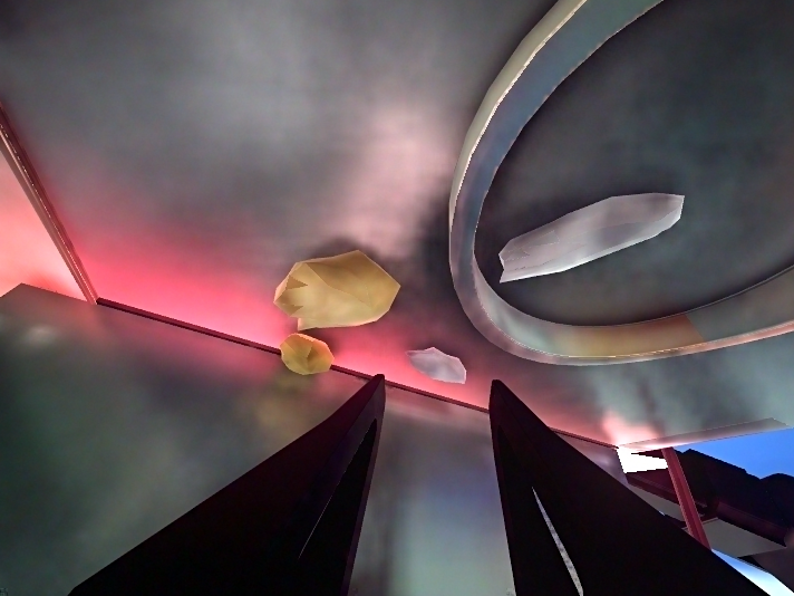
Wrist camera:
Which side would I find point (706, 380) on relative to my fingers, left or right?
(A) left (B) right
Answer:
(B) right
How much do the fingers need to go left or right to get in line with point (355, 357)?
(A) left 1.3 inches (B) right 1.3 inches
Answer:
(A) left 1.3 inches
Please state the horizontal and vertical adjustment that aligns the gripper's axis with point (541, 396).
(A) left 2.0 inches, down 0.9 inches (B) right 2.0 inches, down 0.9 inches (C) right 2.0 inches, up 0.9 inches (D) left 2.0 inches, up 0.9 inches
Answer:
(B) right 2.0 inches, down 0.9 inches
What depth would a depth sensor at the camera report for point (706, 380)?
(A) 4.2 inches (B) 2.7 inches
Answer:
(A) 4.2 inches
tcp to point (355, 357) along the approach axis, how far
Use inches.
Answer:
0.4 inches
